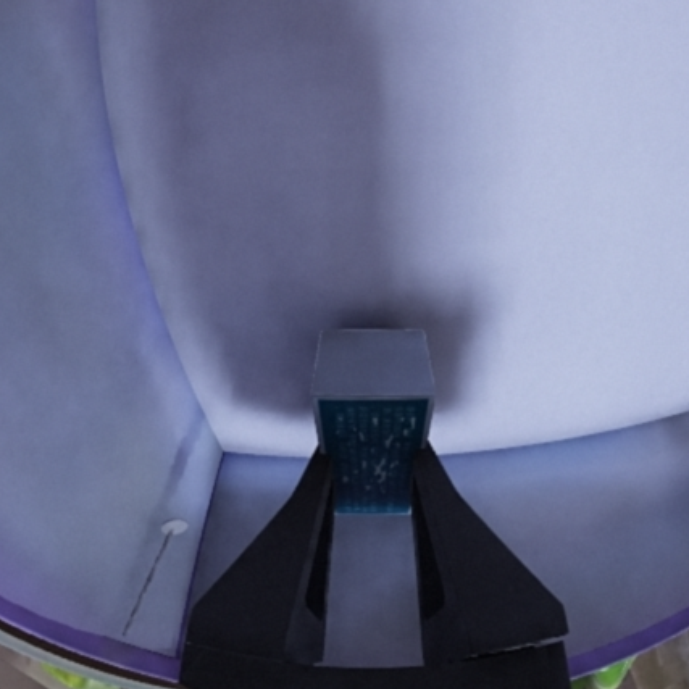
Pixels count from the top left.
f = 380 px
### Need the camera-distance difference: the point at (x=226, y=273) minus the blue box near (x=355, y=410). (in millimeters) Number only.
23

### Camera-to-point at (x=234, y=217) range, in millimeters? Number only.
107

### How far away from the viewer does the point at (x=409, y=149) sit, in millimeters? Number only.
91

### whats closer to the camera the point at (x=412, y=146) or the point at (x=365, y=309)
point at (x=412, y=146)

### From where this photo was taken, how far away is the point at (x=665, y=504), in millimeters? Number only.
135

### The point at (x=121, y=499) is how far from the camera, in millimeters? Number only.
113

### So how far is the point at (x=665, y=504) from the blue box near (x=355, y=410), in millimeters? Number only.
177

